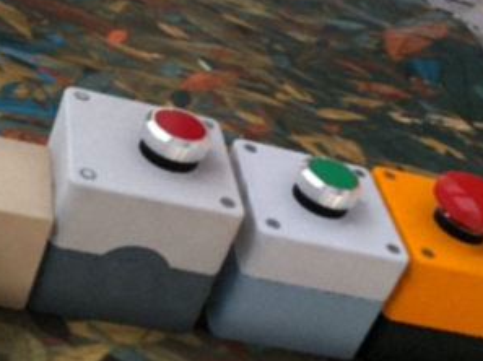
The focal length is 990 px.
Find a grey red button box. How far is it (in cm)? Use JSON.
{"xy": [153, 179], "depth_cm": 40.4}
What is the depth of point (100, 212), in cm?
39.3
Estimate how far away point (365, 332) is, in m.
0.451
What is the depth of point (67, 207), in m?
0.390
